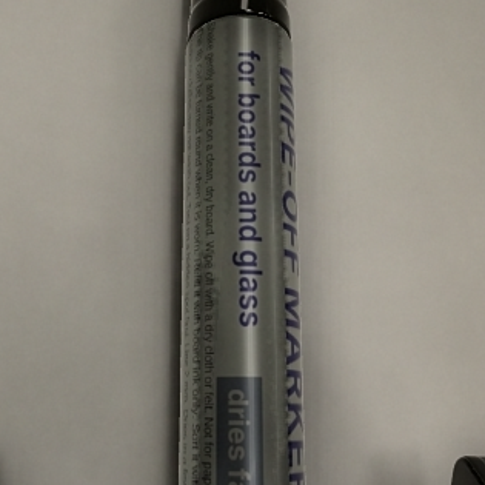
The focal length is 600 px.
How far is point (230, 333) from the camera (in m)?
0.08
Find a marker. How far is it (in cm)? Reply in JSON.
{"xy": [242, 465], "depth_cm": 8.0}
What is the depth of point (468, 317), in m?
0.10
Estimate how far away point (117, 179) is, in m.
0.11
